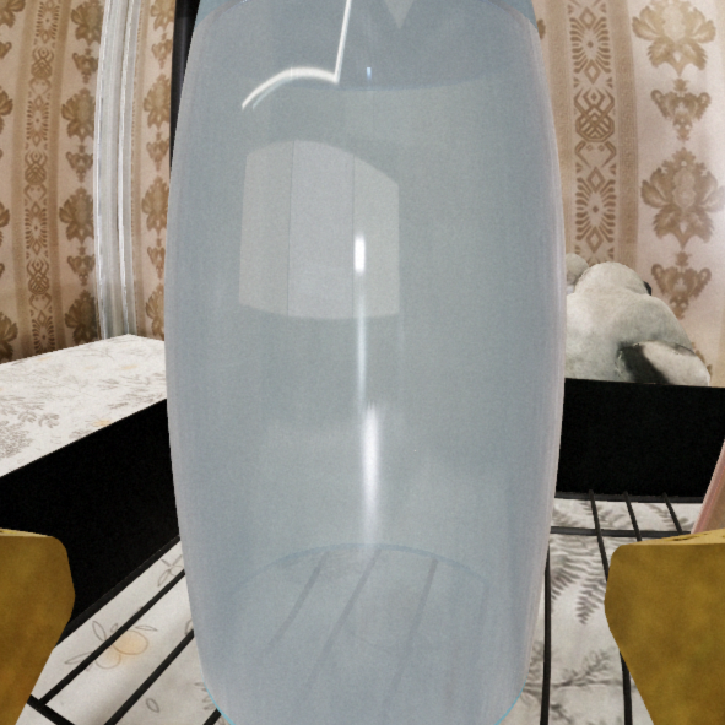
Question: Depth comparison between the blue grey cup located at <375, 476> and the black dish rack located at <91, 479>: which is farther?
Answer: black dish rack

Question: What is the distance between the camera and the point at <72, 360> in centimetres? Digits only.
Answer: 45.9

Question: How far is the point at <162, 266> from me, looking through this camera in centimetres? Digits only.
Answer: 58.9

Question: Say whether the point at <714, 314> sits closer to the lens than the point at <585, 328> does. Reply YES or NO.
Answer: NO

Question: What is the distance between the camera and the point at <97, 265> in centimetres? Digits only.
Answer: 59.6

